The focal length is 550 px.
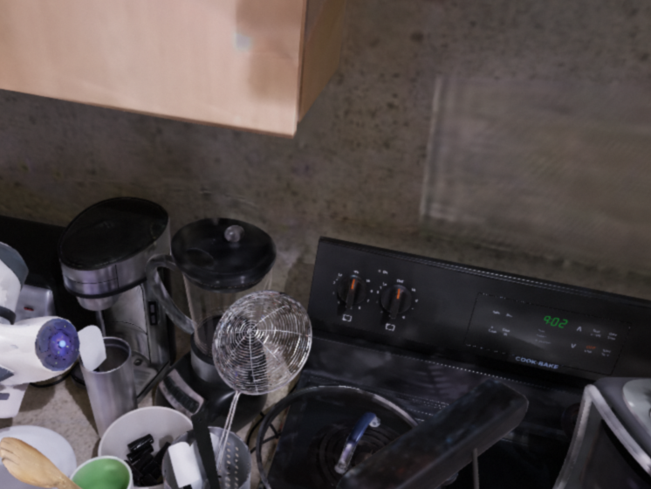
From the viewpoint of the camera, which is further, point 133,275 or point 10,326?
point 133,275

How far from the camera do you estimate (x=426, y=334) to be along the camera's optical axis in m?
0.93

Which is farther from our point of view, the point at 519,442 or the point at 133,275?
the point at 519,442

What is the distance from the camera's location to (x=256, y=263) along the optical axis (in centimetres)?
82.9

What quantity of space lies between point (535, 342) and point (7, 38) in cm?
84.8

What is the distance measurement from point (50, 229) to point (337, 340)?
2.013 ft

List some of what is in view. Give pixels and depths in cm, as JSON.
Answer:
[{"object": "wooden spatula", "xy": [15, 455], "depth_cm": 60.4}, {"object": "wire mesh strainer", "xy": [217, 335], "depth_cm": 78.7}]

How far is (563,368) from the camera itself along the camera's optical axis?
90.8 cm

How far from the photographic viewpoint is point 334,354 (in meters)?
1.01

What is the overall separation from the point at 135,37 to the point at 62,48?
95 millimetres

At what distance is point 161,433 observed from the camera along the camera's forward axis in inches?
35.97

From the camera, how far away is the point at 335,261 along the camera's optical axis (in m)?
0.92

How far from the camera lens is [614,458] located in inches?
20.74

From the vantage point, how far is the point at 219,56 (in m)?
0.59

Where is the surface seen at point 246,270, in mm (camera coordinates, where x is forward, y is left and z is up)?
(811, 117, -39)

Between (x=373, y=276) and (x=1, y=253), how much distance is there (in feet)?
1.79

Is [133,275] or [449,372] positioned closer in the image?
[133,275]

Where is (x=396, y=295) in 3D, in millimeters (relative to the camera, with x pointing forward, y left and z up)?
(877, -110, -81)
